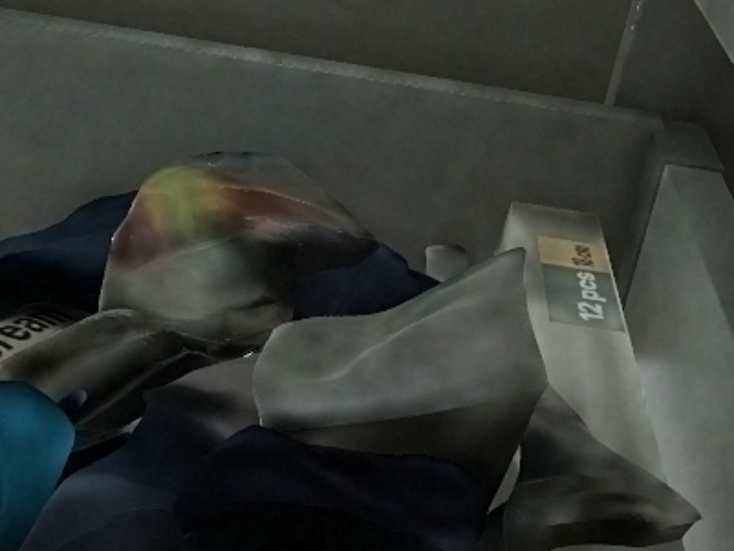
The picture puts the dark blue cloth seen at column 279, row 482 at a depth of twenty-one centimetres.
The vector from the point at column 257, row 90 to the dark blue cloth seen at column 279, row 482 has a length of nineteen centimetres.
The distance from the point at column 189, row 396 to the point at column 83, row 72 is sixteen centimetres.
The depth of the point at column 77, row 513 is twenty-one centimetres.
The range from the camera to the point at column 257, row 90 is thirty-eight centimetres.
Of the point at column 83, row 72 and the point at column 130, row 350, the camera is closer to the point at column 130, row 350.
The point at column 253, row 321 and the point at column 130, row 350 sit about three centimetres from each other.
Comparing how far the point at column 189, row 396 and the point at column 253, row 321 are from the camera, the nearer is the point at column 189, row 396.
